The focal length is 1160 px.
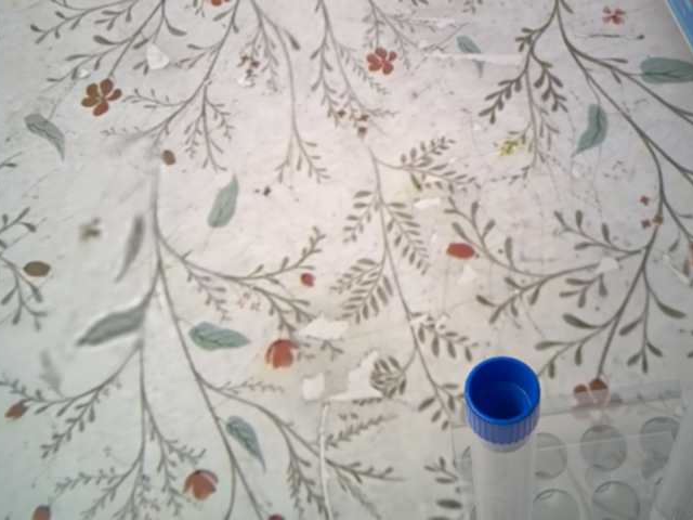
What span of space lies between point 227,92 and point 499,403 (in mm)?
285

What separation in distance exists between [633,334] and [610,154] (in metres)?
0.081

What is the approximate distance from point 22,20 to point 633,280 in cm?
30.4

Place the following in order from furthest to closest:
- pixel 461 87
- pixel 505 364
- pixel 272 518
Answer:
pixel 461 87
pixel 272 518
pixel 505 364

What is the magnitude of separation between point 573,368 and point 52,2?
0.982 ft

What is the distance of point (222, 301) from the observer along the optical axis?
453mm

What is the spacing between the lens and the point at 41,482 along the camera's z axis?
423 millimetres

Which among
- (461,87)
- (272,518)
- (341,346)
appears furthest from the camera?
(461,87)

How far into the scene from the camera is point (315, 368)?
433mm

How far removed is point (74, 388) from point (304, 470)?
0.096m

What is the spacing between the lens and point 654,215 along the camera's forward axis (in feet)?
1.478

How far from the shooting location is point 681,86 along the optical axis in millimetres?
481

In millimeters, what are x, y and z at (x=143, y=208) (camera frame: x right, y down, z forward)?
(-84, -21, 480)

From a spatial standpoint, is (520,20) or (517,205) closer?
(517,205)

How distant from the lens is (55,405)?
43.8 cm

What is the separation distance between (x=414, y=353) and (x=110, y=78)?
0.636ft

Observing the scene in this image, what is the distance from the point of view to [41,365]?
0.448m

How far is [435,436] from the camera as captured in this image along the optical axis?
16.31 inches

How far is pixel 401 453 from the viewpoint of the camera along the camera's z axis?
41.2cm

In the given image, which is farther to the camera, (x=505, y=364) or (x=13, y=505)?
(x=13, y=505)

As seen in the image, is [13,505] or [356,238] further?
[356,238]

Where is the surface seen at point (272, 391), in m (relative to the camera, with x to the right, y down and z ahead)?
(-0.027, 0.049, 0.431)

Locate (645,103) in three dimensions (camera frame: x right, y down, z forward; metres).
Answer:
(0.124, -0.065, 0.478)
